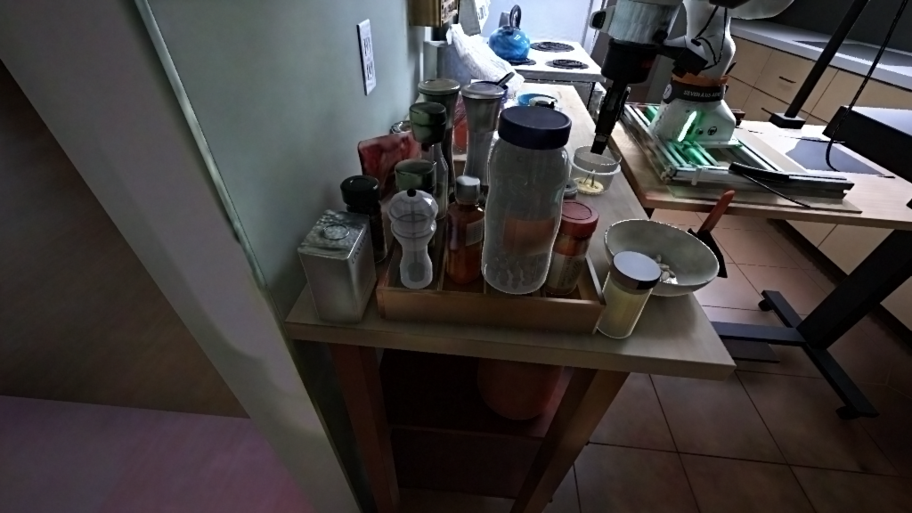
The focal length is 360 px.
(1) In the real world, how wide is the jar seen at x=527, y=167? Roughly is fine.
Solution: Around 7 cm.
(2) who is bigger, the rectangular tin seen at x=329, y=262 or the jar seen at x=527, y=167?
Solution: The jar.
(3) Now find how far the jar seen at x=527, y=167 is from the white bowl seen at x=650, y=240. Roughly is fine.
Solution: Around 33 cm.
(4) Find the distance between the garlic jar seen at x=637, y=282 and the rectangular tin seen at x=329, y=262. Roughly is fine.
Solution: Around 32 cm.
